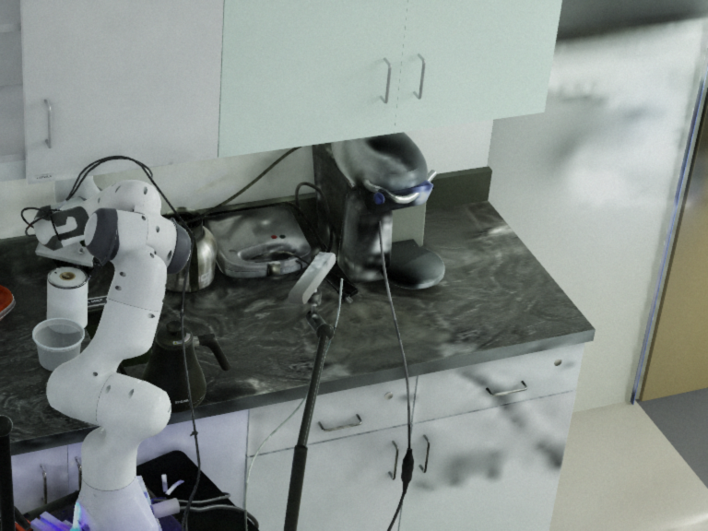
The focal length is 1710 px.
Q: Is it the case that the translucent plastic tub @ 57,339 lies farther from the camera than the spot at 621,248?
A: no
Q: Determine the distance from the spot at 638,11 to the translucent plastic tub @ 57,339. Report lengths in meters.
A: 1.74
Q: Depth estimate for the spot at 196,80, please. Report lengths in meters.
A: 3.69
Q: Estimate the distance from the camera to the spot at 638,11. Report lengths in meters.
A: 4.49
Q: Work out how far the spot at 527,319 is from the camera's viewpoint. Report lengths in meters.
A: 4.19
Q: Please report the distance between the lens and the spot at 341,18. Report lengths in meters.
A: 3.75
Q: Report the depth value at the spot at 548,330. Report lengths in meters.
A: 4.16
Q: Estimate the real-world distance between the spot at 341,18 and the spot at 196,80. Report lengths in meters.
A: 0.35
